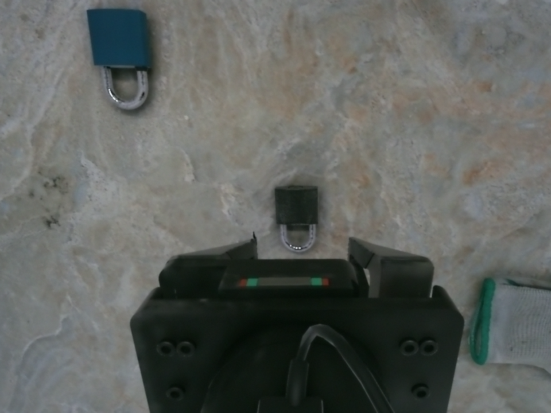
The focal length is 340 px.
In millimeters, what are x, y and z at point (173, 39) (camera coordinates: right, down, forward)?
(-70, -116, 244)

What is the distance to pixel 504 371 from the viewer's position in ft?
0.90

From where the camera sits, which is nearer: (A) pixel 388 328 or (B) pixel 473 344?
(A) pixel 388 328

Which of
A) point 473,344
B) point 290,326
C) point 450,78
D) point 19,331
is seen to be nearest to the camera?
point 290,326

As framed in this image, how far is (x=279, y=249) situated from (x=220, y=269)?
15.2cm

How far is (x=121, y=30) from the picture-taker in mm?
232

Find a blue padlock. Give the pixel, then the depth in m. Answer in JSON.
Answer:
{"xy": [120, 28], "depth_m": 0.232}

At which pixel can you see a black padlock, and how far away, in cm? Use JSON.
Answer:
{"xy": [287, 198], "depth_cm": 24.8}

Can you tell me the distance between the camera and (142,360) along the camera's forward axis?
0.369 ft

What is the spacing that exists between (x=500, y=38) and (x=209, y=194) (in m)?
0.23

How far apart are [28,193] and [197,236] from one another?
137 millimetres

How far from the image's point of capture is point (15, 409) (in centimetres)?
35.4

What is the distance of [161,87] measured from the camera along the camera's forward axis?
253 mm

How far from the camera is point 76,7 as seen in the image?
24.8 centimetres

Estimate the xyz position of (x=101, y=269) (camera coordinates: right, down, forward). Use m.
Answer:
(-0.144, 0.053, 0.300)

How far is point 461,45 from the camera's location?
21.7 cm

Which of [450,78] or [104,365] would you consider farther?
[104,365]

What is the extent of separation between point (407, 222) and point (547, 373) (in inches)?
7.32

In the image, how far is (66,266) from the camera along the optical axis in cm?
30.4
